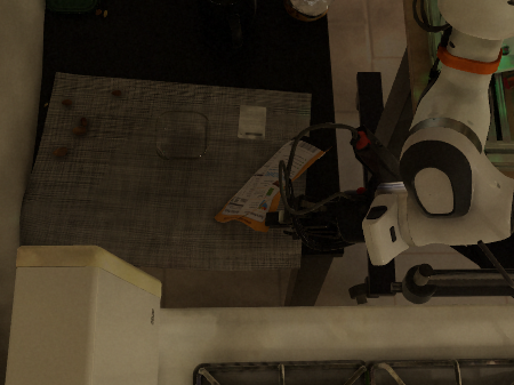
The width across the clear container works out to 4 inches.
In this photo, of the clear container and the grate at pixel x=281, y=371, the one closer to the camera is the grate.
